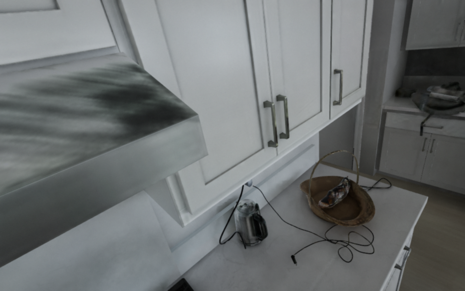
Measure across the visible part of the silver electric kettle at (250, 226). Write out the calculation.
True size ≈ 22.2 cm
Edges: (240, 200), (258, 243)
Size in the image = √((258 − 240)² + (243 − 200)²) = 47 px
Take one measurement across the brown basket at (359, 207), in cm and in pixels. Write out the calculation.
True size ≈ 28.5 cm
Edges: (308, 203), (358, 184)
Size in the image = √((358 − 308)² + (203 − 184)²) = 53 px
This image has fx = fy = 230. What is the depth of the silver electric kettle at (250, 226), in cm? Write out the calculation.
Distance = focal length × true size / size in the image = 230 × 22.2 / 47 = 108.6 cm
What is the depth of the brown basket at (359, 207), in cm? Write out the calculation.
Distance = focal length × true size / size in the image = 230 × 28.5 / 53 = 123.7 cm
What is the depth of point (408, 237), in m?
1.00
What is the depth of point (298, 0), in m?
0.67
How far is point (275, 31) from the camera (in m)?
0.63
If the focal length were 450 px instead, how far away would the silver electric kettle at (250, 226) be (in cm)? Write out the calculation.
Distance = focal length × true size / size in the image = 450 × 22.2 / 47 = 212.6 cm
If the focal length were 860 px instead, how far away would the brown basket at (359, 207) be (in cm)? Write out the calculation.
Distance = focal length × true size / size in the image = 860 × 28.5 / 53 = 462.5 cm
